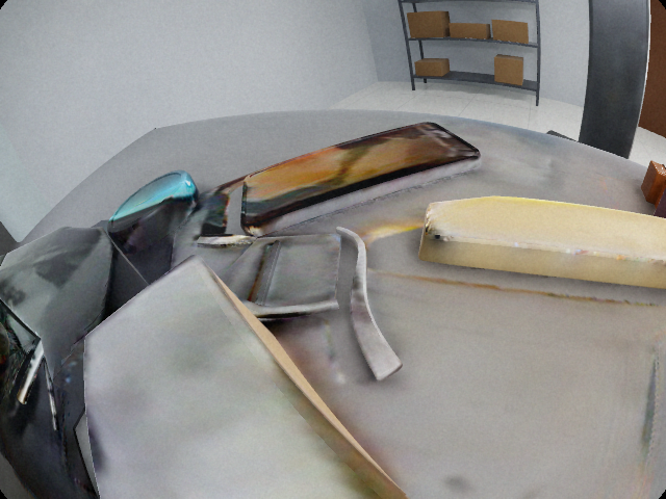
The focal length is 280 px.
depth of the pale yellow sanding block located at (544, 242)
Give it in centimeters.
Answer: 8.8
Which is further off, the surface at (375, 337) or the teal tin located at (162, 192)?
Answer: teal tin located at (162, 192)
Could you work out the distance between the surface at (375, 337) and the surface at (391, 154)? Give it in centimeters.
Answer: 12.9
